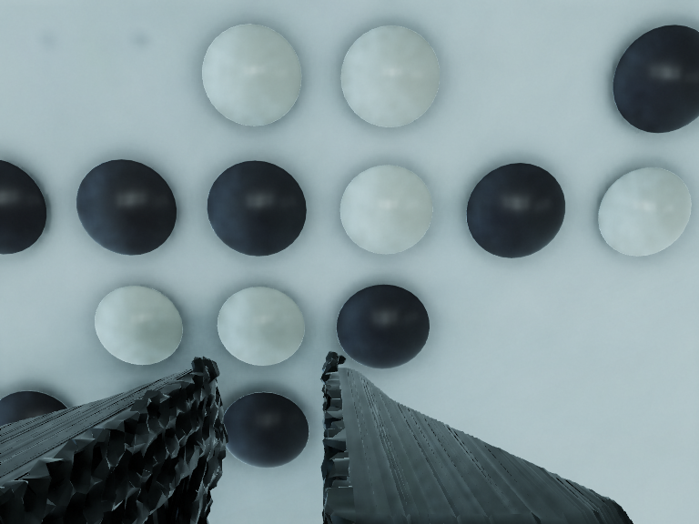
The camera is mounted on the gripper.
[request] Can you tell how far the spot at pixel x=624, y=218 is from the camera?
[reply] Approx. 13.0 cm.
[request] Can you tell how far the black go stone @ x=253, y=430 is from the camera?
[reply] Approx. 14.4 cm.
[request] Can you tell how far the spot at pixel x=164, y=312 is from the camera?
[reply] Approx. 13.7 cm.
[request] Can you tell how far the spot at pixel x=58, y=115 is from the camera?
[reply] Approx. 12.8 cm.
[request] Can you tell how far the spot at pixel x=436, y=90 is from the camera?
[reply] Approx. 12.4 cm.
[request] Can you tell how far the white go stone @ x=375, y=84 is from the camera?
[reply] Approx. 12.0 cm.
